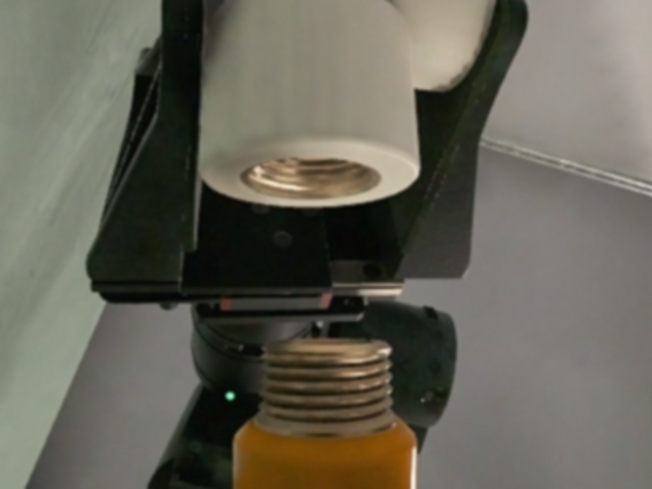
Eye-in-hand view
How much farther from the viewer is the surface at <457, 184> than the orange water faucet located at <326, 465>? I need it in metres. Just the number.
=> 0.045
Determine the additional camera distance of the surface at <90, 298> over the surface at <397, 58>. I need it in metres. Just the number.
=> 0.513
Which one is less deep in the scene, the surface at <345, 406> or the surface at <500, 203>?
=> surface at <345, 406>
